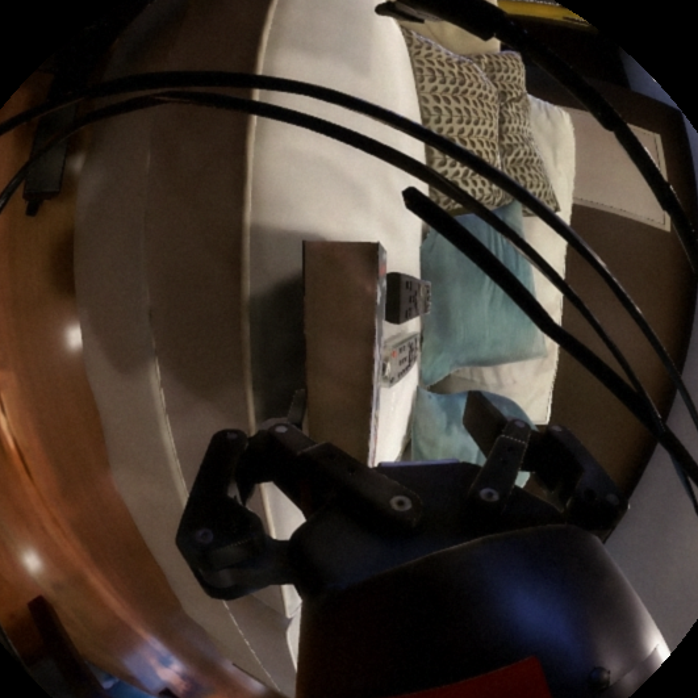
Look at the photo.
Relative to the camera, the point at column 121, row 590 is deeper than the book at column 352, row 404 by 26.6 cm.
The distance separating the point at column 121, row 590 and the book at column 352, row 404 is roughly 83.8 cm.
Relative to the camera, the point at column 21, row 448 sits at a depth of 26.2 cm.
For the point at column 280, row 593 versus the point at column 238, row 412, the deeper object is the point at column 280, row 593.
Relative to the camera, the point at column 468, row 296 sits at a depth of 49.7 cm.
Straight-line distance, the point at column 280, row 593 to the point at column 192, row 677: 118.6 cm.
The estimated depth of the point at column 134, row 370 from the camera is 26.1 cm.
